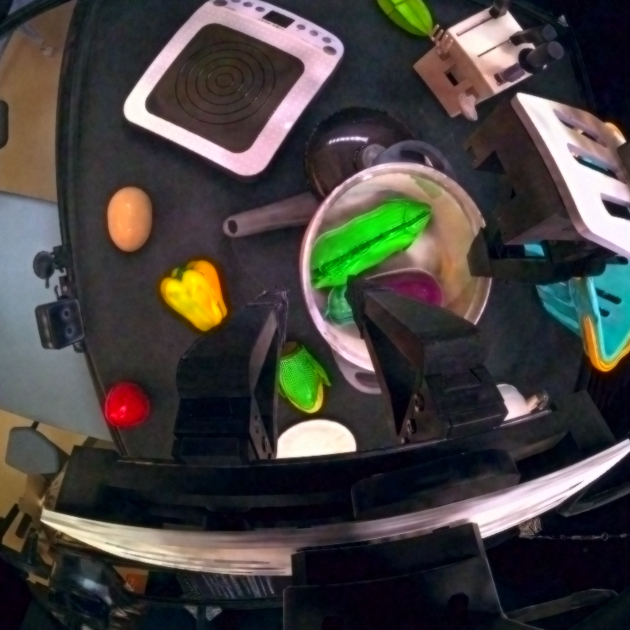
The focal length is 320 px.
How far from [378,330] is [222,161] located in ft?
0.661

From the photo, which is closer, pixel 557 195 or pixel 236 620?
pixel 557 195

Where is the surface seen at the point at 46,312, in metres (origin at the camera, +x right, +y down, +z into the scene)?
(-0.249, -0.001, 0.218)

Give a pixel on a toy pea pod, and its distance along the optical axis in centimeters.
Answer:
(398,214), 18.3 centimeters

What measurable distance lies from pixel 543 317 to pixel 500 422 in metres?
0.417

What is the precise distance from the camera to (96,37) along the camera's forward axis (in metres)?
0.194

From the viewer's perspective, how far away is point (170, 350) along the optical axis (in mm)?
300

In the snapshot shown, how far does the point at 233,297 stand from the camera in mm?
298

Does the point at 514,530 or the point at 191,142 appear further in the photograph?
the point at 514,530

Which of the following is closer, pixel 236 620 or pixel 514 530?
pixel 236 620

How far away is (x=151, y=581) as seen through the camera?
0.482 metres

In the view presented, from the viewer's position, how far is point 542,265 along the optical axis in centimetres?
10.4

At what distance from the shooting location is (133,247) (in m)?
0.241

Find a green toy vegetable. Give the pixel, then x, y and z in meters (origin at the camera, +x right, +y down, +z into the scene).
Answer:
(414, 16), at (0.110, -0.328, 0.224)

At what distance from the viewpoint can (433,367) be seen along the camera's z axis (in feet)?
0.250

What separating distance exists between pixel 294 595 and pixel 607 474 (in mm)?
670

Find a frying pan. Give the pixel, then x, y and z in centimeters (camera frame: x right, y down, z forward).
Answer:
(270,219), at (-3.6, -7.9, 25.1)

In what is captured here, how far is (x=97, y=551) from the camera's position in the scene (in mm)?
356

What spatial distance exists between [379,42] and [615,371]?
59.8 cm

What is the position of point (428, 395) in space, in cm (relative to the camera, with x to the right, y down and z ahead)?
(2.8, 2.0, 7.4)
